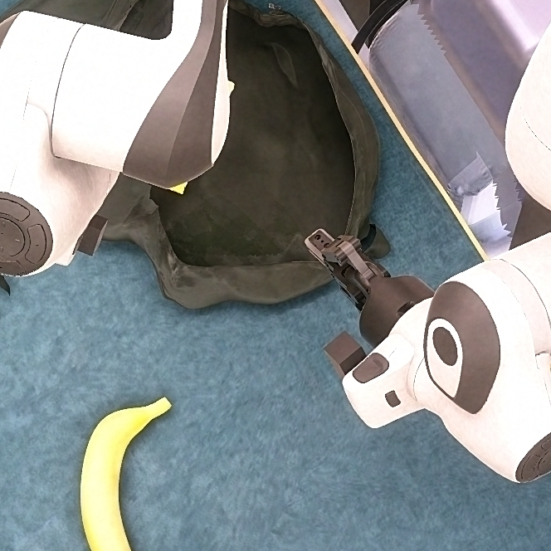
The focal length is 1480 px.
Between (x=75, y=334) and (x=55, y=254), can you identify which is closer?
(x=55, y=254)

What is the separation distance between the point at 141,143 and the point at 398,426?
0.573 m

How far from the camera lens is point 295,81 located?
161.0cm

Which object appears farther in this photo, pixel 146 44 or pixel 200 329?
pixel 200 329

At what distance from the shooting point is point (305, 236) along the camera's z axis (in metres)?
1.541

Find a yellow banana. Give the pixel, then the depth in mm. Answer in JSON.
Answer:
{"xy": [96, 470], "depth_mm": 1444}

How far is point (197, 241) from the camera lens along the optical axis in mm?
1550

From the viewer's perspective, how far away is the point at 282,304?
5.013ft

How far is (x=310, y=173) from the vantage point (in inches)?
61.87

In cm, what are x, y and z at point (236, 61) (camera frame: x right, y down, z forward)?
(-4.3, -23.4, 161.7)

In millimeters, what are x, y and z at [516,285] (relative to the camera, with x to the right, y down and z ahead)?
(187, 8, 1147)

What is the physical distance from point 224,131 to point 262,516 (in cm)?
54.0

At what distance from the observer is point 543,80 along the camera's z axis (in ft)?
3.047

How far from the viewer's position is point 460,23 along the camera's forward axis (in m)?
1.702

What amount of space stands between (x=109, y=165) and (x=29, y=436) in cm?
53.3

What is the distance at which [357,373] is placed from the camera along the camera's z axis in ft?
4.151

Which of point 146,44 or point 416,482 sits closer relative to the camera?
point 146,44

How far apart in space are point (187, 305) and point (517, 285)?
1.505 feet
